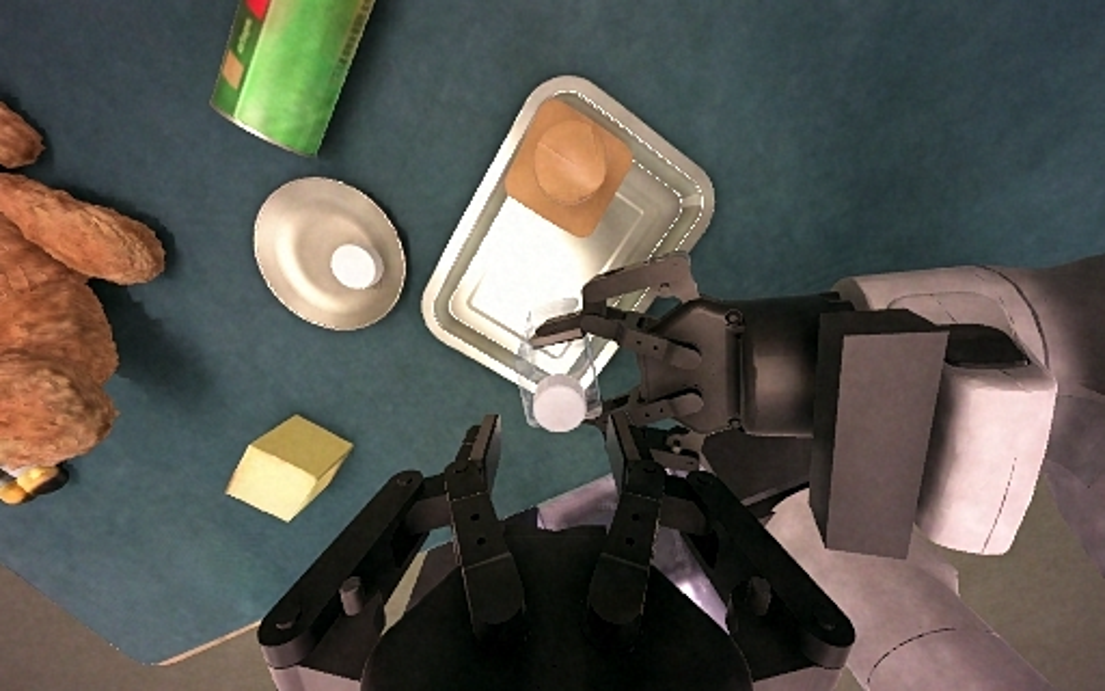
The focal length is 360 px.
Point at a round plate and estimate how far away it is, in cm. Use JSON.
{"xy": [292, 275], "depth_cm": 34.1}
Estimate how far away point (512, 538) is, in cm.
10.7
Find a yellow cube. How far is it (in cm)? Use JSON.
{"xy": [307, 456], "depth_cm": 36.0}
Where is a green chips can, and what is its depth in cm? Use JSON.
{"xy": [262, 57], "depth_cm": 23.5}
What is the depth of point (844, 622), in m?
0.084
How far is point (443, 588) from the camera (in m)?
0.092
